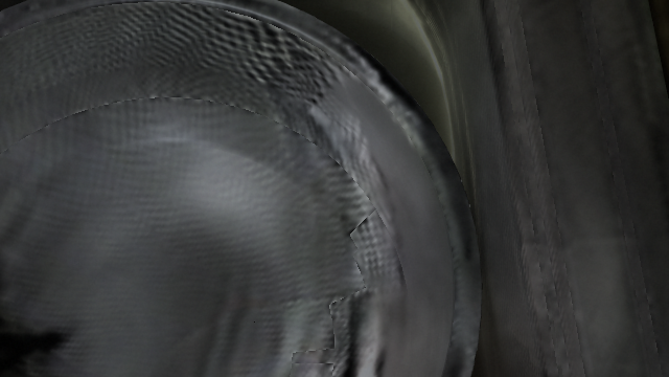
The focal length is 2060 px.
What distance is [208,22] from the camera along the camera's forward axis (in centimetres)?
60.8

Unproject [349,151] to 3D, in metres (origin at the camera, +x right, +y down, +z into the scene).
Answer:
(0.005, -0.011, 0.617)

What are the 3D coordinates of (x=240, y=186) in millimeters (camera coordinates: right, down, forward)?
(-29, 0, 636)

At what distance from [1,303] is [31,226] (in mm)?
25

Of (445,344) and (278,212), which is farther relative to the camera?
(278,212)

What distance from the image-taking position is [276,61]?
2.010 feet

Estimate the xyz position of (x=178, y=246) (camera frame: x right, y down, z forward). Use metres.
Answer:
(-0.048, 0.018, 0.637)

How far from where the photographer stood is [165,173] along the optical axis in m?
0.640

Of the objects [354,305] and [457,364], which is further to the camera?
[354,305]

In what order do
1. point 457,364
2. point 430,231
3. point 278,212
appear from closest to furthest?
point 457,364, point 430,231, point 278,212

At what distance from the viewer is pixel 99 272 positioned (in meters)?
0.636

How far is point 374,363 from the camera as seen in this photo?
0.607 m

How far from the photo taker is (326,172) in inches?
24.59

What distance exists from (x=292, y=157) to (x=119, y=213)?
57 mm

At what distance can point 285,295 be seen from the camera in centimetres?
62.8

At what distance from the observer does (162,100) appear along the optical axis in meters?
0.634

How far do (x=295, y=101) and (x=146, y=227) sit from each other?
63mm

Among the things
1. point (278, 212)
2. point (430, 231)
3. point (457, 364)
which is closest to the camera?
point (457, 364)

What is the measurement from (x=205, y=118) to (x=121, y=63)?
0.031m

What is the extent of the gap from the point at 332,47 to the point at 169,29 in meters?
0.054

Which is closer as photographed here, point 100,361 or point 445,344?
point 445,344

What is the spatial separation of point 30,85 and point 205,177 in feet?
0.199

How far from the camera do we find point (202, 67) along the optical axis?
626 millimetres
